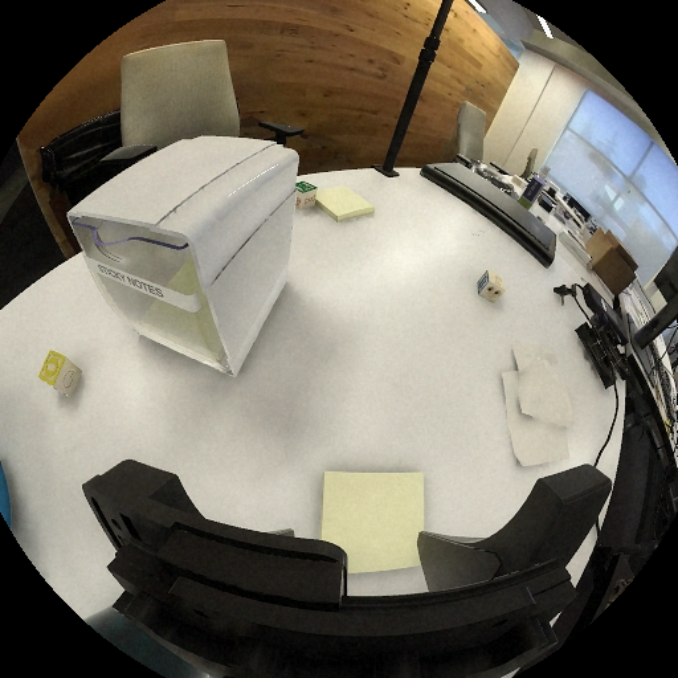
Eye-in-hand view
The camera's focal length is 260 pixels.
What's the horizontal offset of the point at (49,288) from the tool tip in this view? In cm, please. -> I'd say 40.2 centimetres to the left.
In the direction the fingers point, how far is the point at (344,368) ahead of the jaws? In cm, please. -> 11.3 centimetres along the approach axis.
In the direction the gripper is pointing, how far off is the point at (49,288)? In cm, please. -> About 5.7 centimetres.
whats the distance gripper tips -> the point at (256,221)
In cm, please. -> Around 19.3 centimetres to the point at (256,221).
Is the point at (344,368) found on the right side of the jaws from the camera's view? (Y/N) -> N
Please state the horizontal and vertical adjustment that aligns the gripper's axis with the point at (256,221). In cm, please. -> Move 6.0 centimetres to the left and 18.0 centimetres up.
